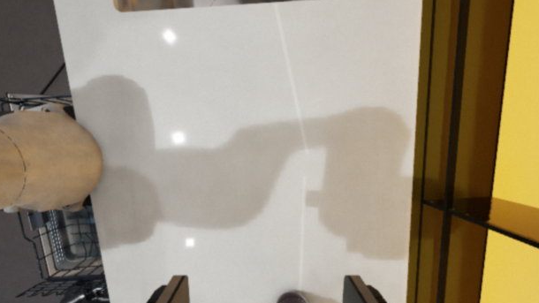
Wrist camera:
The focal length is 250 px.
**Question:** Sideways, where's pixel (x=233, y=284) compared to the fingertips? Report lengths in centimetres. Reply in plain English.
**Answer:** The lateral shift required before the jaws line up with pixel (x=233, y=284) is 6 centimetres to the left.

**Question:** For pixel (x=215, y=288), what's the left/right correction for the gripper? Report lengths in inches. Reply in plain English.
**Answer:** The left/right displacement of pixel (x=215, y=288) relative to the tool tip is 4 inches to the left.

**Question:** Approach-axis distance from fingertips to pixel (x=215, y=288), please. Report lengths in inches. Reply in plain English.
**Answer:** Pixel (x=215, y=288) lies ahead of the gripper tips, along the gripper axis, by 12 inches.

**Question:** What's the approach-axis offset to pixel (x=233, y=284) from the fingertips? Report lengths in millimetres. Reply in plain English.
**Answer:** Depth-wise, along the approach, pixel (x=233, y=284) lies in front of the fingers by 302 millimetres.

